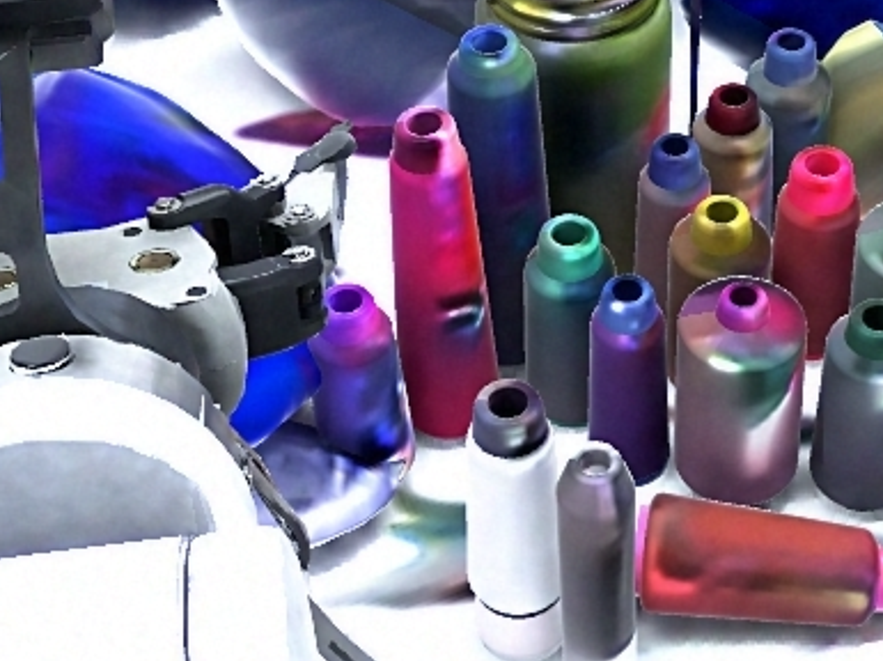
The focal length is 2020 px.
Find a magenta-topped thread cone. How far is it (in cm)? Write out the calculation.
Position in the image: (760, 327)
Edges: (674, 388), (802, 393)
Apparent size = √((802 − 674)² + (393 − 388)²) = 128 px
True size ≈ 5.5 cm
Distance = focal length × true size ÷ apparent size = 2020 × 5.5 ÷ 128 = 86.8 cm
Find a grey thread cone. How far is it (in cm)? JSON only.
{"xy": [852, 464], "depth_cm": 87.5}
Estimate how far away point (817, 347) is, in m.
0.958
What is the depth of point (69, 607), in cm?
35.1
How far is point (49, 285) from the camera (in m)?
0.442
